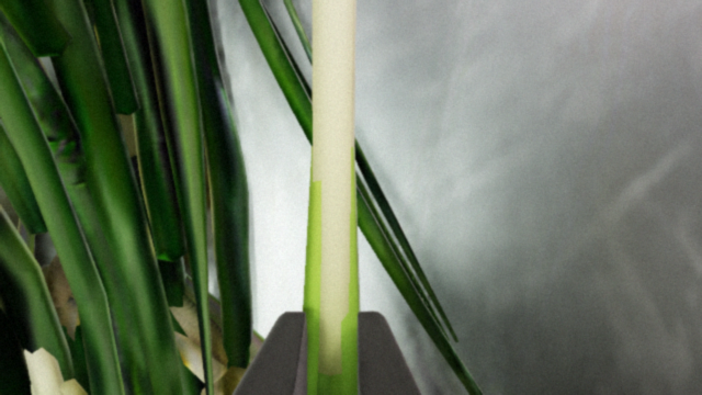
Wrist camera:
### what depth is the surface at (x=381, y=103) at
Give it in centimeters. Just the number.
17.5

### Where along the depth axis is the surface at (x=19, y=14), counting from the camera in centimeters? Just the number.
14.3

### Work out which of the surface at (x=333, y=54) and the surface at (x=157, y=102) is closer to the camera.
surface at (x=333, y=54)

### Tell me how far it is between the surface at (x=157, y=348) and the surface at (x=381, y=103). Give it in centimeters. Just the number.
8.0

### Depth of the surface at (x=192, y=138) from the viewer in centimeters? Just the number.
16.3

